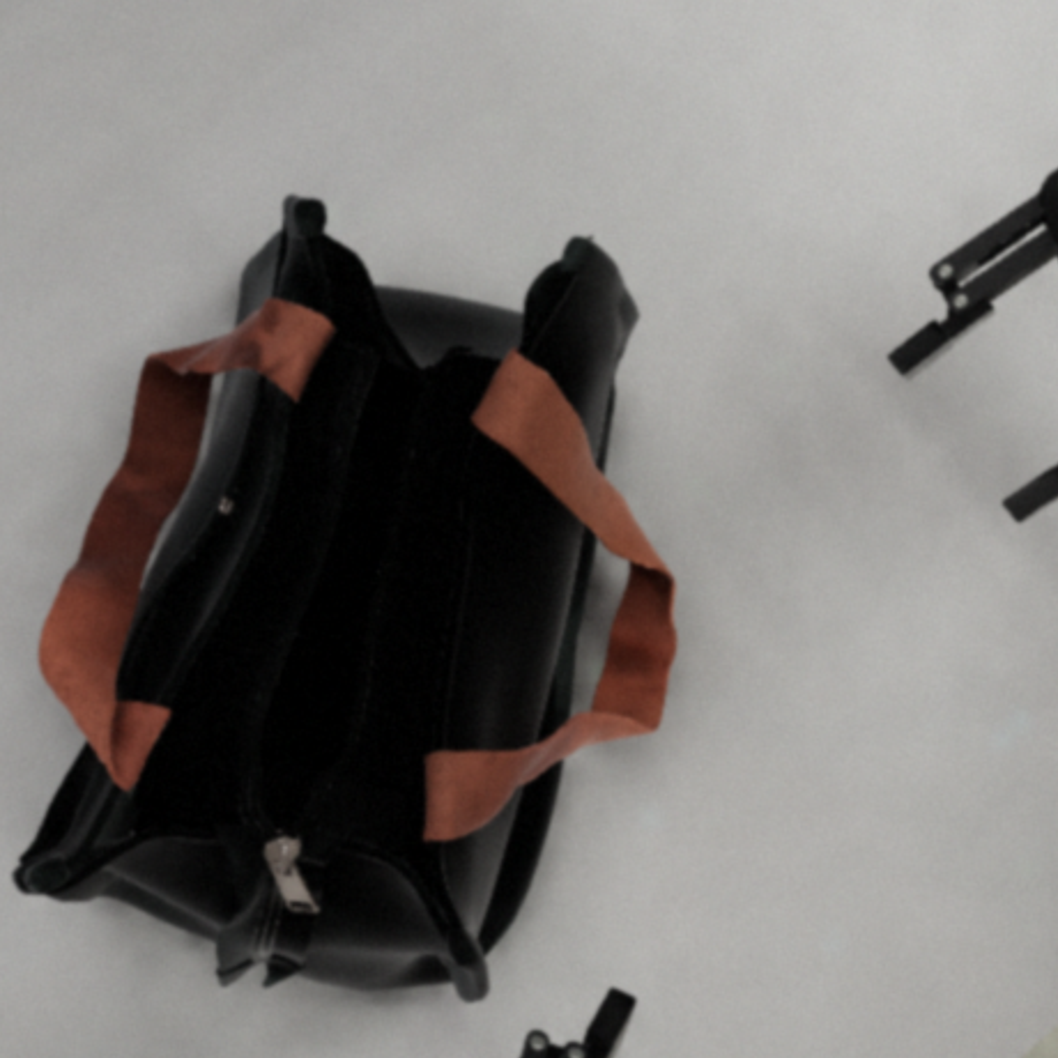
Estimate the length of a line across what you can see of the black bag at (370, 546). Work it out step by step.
True span ≈ 24.6 cm
Edge pixels: (313, 981), (405, 287)
Apparent span = √((405 − 313)² + (981 − 287)²) = 700 px
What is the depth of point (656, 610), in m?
0.687
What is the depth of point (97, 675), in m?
0.568
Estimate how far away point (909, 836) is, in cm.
73.8
